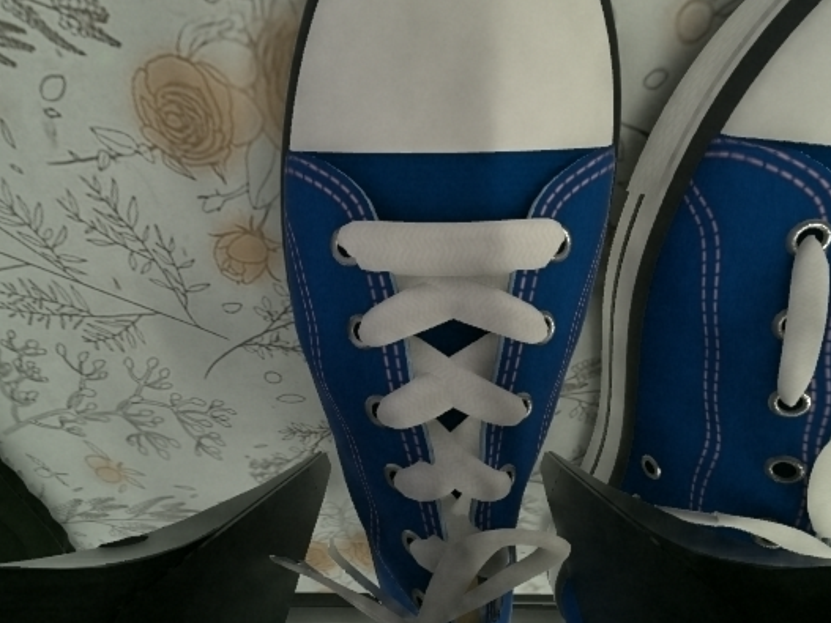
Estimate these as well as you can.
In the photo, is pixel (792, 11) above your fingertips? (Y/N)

Y

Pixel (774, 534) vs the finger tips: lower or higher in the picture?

lower

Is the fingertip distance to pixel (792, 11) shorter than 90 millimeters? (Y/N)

N

